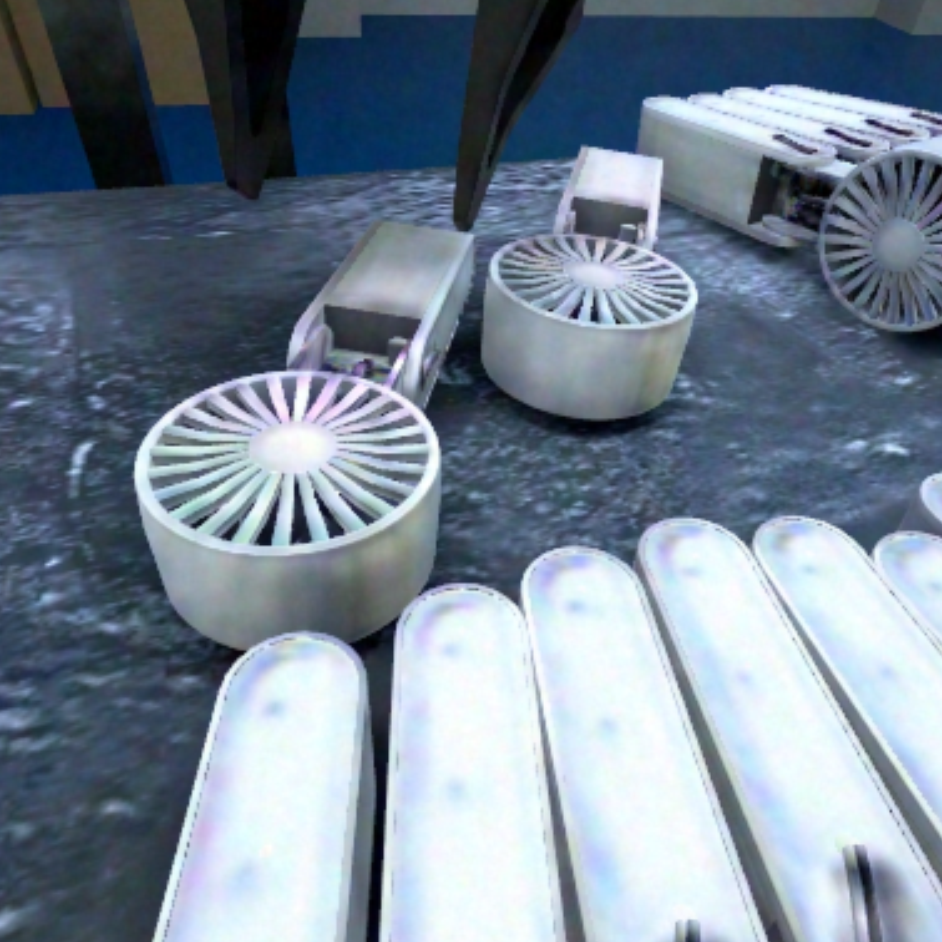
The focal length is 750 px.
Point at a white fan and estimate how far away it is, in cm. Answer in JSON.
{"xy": [315, 522], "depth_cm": 15.3}
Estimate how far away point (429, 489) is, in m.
0.17
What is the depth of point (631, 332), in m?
0.21
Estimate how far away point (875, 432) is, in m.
0.25
